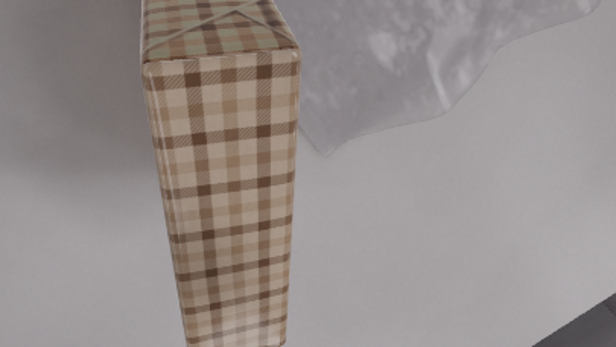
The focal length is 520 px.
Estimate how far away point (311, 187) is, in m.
0.272
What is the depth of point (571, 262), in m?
0.415
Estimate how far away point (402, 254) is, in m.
0.333
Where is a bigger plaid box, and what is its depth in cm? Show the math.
Location: (231, 198)
Edges: (154, 148), (296, 148)
Span in pixels = 296 − 154 = 142 px
Physical span ≈ 3.0 cm
Distance = focal length × physical span / span in pixels = 520 × 3.0 / 142 = 11.0 cm
